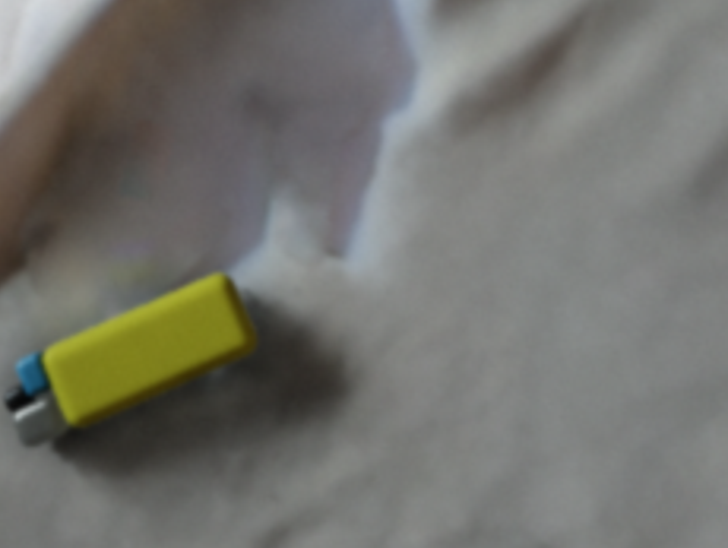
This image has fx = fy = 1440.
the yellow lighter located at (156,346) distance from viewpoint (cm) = 34.0
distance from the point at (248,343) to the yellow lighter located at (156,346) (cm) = 2.2
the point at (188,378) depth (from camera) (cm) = 34.2
